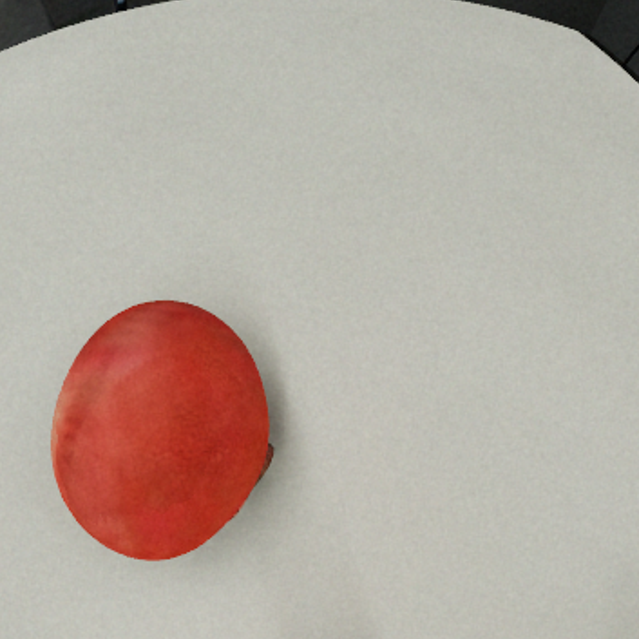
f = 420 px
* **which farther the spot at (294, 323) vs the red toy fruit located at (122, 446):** The spot at (294, 323)
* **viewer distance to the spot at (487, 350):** 132mm
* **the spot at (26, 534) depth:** 88mm
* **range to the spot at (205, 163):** 160mm
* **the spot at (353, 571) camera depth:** 96mm
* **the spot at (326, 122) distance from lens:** 180mm
